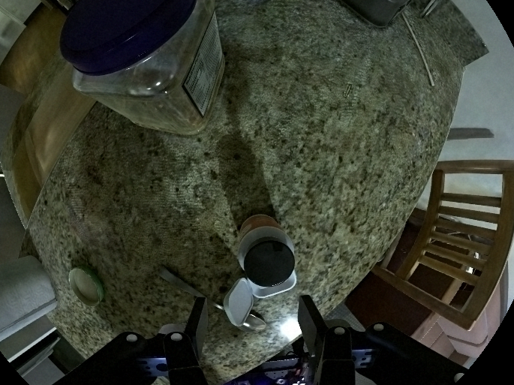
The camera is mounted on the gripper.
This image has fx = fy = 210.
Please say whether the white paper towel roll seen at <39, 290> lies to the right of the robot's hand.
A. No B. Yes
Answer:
A
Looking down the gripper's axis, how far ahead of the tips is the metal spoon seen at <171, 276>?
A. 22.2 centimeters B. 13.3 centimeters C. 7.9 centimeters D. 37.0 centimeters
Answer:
B
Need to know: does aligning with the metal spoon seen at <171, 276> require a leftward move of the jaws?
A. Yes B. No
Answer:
A
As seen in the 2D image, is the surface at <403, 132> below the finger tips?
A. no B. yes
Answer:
A
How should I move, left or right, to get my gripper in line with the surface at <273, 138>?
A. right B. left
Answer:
A
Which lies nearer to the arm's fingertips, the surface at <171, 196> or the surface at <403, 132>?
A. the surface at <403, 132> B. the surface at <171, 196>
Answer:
B
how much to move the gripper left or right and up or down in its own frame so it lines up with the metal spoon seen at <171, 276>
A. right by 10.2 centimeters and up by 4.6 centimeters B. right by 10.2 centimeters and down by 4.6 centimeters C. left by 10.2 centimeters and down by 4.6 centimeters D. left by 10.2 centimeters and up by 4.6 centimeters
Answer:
C
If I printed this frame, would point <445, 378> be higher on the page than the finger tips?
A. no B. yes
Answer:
A
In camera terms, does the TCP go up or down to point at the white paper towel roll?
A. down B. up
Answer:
A
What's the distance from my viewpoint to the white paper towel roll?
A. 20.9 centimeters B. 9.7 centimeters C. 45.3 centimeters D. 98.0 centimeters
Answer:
A
